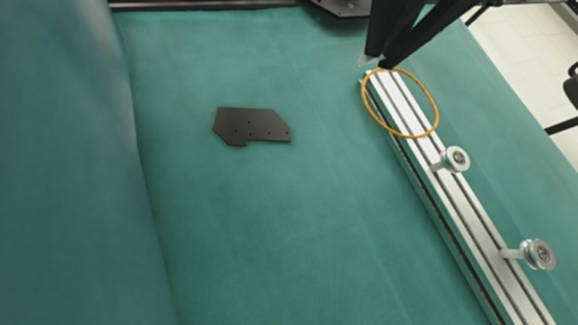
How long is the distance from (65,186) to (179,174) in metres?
0.098

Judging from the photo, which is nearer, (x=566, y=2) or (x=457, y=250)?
(x=457, y=250)

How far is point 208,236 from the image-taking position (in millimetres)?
231

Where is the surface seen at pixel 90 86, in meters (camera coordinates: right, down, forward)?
(-0.191, -0.074, 0.215)

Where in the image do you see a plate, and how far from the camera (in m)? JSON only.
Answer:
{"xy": [266, 124], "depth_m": 0.292}

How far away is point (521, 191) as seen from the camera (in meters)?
0.377

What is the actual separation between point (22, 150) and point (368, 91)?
374mm

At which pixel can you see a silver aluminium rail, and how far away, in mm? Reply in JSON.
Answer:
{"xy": [511, 305], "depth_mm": 268}

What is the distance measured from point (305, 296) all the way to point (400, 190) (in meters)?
0.191

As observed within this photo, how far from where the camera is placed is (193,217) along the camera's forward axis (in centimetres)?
23.3

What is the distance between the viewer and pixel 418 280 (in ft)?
0.894

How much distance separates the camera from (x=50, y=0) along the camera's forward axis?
8.01 inches

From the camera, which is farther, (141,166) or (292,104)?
(292,104)

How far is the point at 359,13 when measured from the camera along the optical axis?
0.388 metres

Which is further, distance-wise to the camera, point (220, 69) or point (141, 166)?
point (220, 69)

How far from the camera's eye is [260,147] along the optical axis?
28.2cm

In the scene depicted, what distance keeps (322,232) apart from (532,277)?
325mm

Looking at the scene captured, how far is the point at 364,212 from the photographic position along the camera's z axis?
287 mm

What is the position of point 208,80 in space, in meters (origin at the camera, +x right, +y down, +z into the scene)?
(-0.107, -0.110, 0.297)
